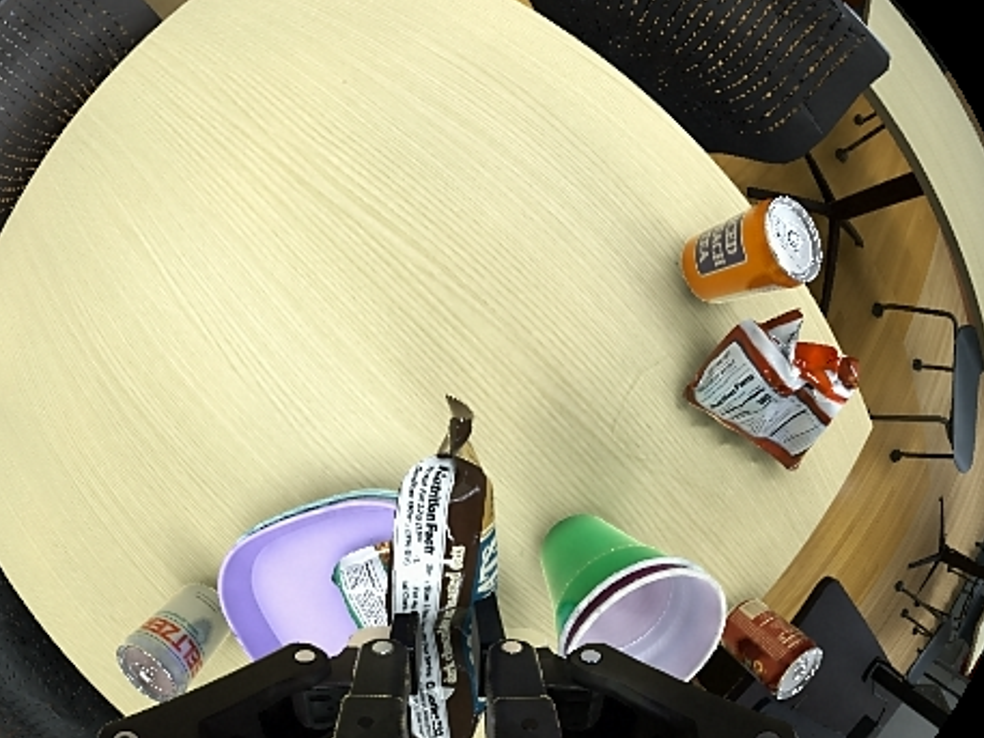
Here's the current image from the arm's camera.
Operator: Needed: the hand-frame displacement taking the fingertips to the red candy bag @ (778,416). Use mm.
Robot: 247 mm right, 52 mm up and 110 mm forward in the hand's frame.
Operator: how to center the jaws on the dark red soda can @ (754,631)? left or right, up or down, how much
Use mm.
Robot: That's 272 mm right and 142 mm down.
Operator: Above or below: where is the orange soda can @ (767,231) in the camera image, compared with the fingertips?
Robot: The orange soda can @ (767,231) appears above the fingertips in the camera image.
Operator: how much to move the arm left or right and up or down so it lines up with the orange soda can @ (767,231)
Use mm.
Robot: The offset is 182 mm right and 164 mm up.
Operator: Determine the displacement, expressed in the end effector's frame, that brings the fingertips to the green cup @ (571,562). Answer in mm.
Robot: The fingertips will meet the green cup @ (571,562) after a gripper-frame move of 71 mm right, 27 mm down and 85 mm forward.
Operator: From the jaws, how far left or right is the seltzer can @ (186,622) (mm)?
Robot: Just about 192 mm left.
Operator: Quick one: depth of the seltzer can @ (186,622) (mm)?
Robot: Looks like 226 mm.
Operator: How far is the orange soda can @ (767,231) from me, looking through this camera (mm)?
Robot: About 171 mm from the camera.
